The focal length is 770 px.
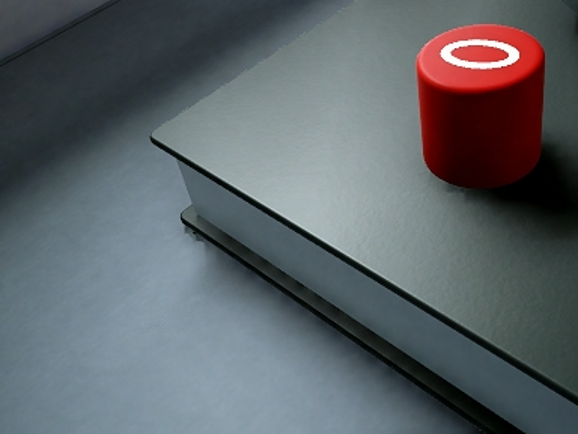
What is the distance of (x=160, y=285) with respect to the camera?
8.84 inches

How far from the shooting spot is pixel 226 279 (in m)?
0.221

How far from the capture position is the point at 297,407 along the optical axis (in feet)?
0.607

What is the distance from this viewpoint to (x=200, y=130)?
216 mm

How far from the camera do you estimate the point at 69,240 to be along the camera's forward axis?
0.247m

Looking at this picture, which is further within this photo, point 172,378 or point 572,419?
point 172,378

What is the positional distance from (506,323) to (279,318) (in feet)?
0.243

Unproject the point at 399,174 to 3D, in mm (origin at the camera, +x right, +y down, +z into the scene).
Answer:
(27, -10, 187)

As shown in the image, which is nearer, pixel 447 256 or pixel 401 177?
pixel 447 256

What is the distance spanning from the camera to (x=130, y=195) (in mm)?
258

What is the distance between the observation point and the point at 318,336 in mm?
200

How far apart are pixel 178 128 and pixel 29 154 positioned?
9.5cm

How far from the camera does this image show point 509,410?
0.164 m

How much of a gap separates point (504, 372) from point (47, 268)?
0.478 feet

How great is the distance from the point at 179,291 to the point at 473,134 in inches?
3.86

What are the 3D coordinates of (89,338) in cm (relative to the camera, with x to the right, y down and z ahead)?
(-5.5, 3.4, 21.5)

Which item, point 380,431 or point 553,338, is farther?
point 380,431

